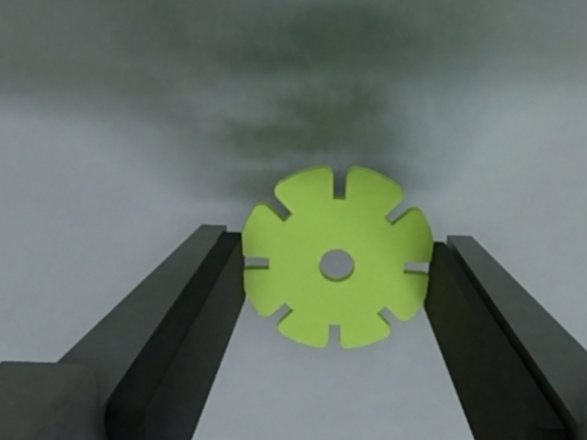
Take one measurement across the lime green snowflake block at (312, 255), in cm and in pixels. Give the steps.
True span ≈ 3.1 cm
Edge pixels: (243, 254), (430, 259)
Span in the image = √((430 - 243)² + (259 - 254)²) = 187 px
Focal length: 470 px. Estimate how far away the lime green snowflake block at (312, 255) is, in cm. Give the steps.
Depth = focal length · true span / span in the image = 470 · 3.1 / 187 = 7.8 cm
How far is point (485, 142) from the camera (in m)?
0.102
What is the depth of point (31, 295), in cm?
10.7
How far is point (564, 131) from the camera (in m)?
0.103
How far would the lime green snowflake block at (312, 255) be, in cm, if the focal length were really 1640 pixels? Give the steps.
Depth = focal length · true span / span in the image = 1640 · 3.1 / 187 = 27.2 cm
